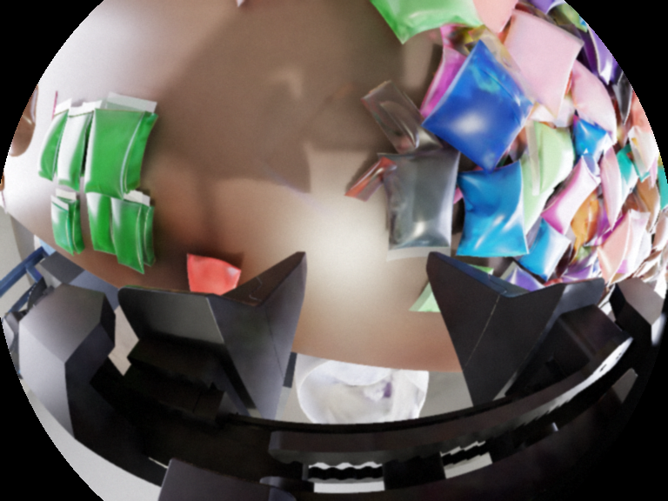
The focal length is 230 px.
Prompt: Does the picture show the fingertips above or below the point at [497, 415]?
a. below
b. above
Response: b

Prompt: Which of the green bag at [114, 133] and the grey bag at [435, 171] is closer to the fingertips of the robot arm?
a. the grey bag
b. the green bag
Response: a

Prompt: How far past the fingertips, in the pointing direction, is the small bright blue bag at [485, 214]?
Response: 2.4 centimetres

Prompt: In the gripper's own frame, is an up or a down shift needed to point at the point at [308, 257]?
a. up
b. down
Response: b

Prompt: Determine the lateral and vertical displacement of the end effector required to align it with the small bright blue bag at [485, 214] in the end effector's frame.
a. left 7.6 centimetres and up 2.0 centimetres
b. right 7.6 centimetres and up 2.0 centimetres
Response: b

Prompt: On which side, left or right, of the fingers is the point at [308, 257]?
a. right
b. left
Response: b

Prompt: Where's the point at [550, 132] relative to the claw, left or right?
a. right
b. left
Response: a

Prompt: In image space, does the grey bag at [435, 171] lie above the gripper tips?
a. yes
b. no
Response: a

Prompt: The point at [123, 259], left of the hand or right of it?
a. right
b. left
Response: b

